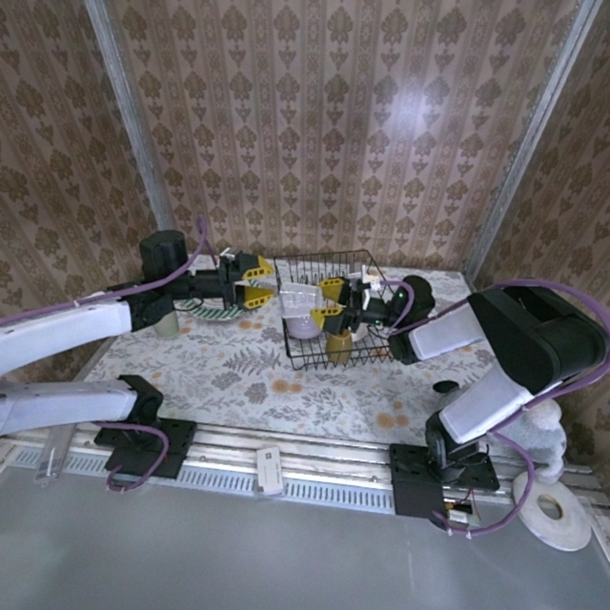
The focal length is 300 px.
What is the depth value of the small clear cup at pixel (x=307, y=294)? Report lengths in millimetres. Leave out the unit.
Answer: 594
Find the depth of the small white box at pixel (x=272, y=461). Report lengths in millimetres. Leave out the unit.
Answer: 604
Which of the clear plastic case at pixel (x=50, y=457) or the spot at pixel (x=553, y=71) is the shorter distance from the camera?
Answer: clear plastic case at pixel (x=50, y=457)
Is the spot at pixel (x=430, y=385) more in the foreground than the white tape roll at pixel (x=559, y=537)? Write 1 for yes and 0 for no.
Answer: 0
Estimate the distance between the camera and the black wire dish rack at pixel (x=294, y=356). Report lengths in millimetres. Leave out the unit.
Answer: 682
